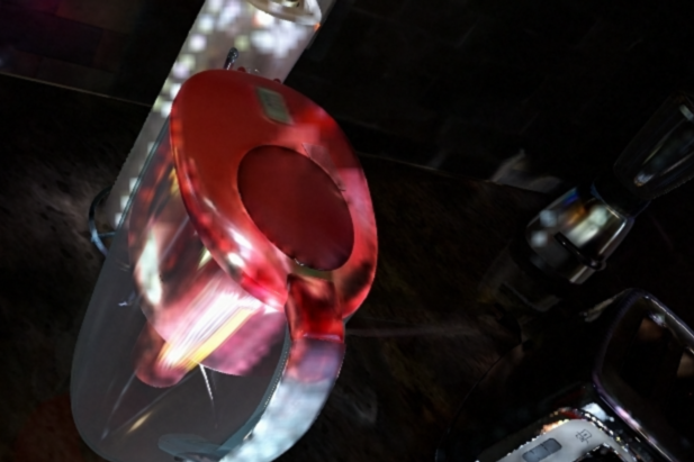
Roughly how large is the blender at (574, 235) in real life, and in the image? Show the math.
True size: about 15.7 cm
Edge pixels: (541, 269), (624, 186)
Apparent size = sqrt((624 - 541)^2 + (269 - 186)^2) = 117 px
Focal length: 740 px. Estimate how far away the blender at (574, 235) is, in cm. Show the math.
Distance from the camera = focal length * true size / apparent size = 740 * 15.7 / 117 = 99.3 cm
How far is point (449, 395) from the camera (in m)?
0.803
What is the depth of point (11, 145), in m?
0.729
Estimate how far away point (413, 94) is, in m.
0.969
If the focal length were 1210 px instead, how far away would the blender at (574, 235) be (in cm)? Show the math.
Distance from the camera = focal length * true size / apparent size = 1210 * 15.7 / 117 = 162.4 cm
